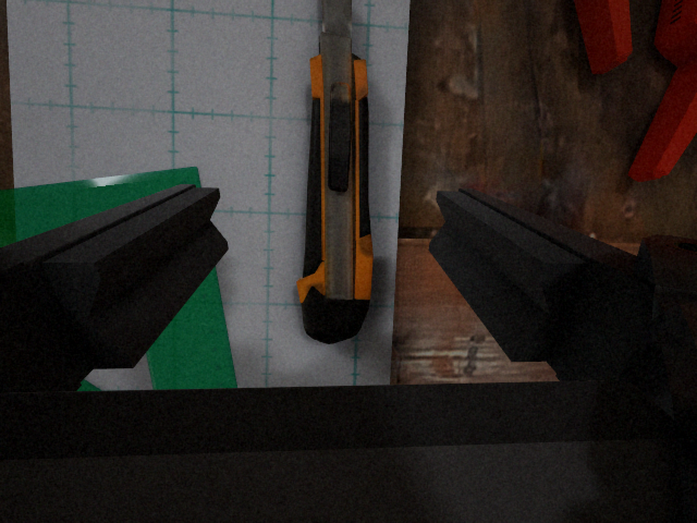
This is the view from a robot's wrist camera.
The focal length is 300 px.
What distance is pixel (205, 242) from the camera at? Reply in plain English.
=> The depth is 9.1 cm.
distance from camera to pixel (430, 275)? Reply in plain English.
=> Depth: 17.5 cm.
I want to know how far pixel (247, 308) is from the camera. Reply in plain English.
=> Looks like 16.5 cm.
